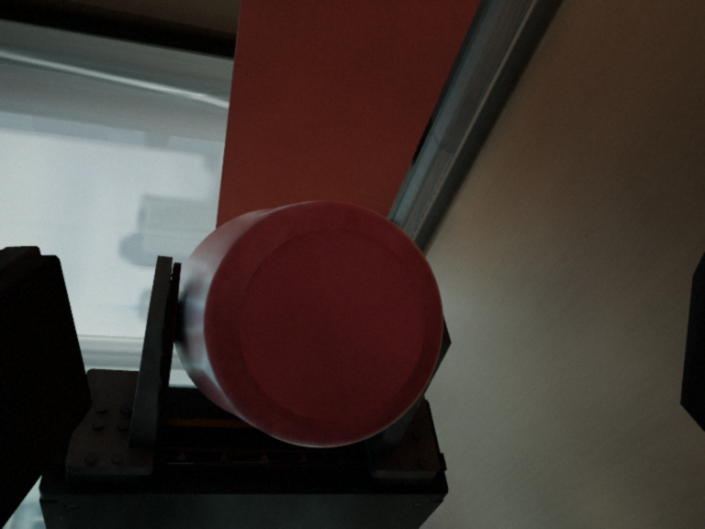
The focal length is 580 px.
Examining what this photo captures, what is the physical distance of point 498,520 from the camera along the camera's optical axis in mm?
755

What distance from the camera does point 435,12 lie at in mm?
780

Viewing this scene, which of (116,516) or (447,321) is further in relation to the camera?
(447,321)

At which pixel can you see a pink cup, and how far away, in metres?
(279, 296), 0.127 metres

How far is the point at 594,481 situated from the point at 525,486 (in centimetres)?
13.1

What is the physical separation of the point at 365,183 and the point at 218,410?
0.813 meters

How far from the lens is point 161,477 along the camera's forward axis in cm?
20.8

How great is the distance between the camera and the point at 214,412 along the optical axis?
231 millimetres

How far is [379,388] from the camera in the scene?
5.17 inches

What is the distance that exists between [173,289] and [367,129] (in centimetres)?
79.9

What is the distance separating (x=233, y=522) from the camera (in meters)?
0.230

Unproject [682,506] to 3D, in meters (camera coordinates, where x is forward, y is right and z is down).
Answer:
(0.481, 0.272, 0.199)

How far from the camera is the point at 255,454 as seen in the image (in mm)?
219

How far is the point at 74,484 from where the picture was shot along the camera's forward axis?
0.199 m

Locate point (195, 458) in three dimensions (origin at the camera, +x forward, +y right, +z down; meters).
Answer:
(0.213, -0.057, 0.071)

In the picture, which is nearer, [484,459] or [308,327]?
[308,327]

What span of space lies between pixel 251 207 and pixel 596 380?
0.654m

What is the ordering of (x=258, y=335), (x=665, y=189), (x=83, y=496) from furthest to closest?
(x=665, y=189)
(x=83, y=496)
(x=258, y=335)
